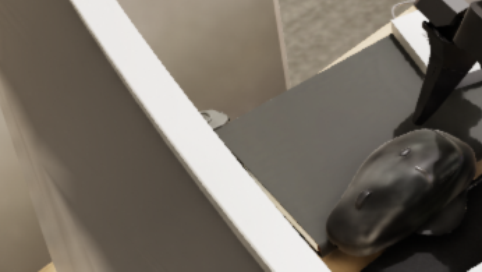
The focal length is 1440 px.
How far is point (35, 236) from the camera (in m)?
1.253
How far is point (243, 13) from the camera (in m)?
1.304
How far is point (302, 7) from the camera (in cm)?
240.2
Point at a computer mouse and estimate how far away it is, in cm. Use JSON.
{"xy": [407, 193], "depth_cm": 103.1}
